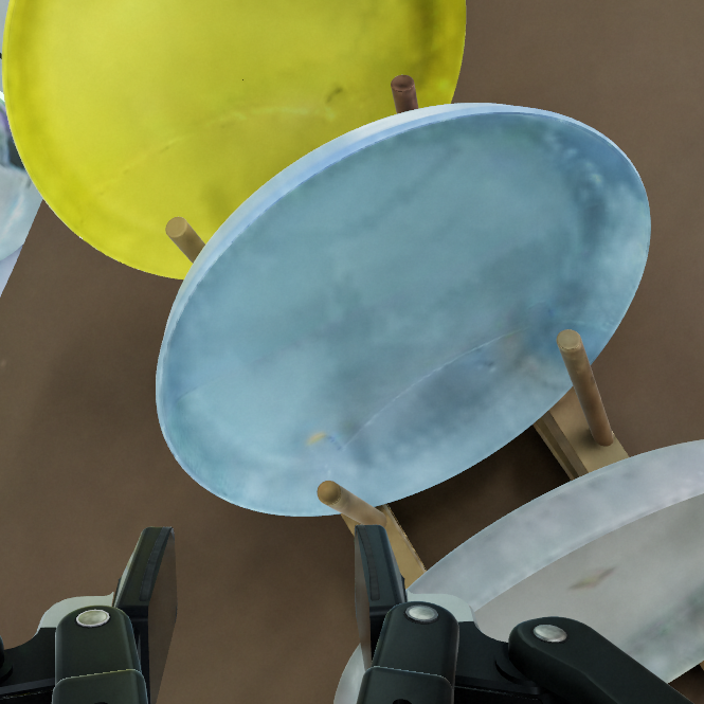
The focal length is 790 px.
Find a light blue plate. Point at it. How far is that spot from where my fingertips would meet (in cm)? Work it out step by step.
Where the fingertips would meet: pixel (266, 565), depth ≈ 17.8 cm
Light blue plate: pixel (439, 226), depth ≈ 26.6 cm
Ahead = object depth - fingertip depth = 26.6 - 17.8 = 8.8 cm
Right of the fingertips ≈ 5.6 cm
Down from the fingertips ≈ -8.9 cm
Distance = √(ahead² + right² + down²) = √(8.8² + 5.6² + (-8.9)²) = 13.7 cm
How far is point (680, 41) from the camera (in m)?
0.44
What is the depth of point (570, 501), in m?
0.20
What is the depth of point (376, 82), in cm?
33.7
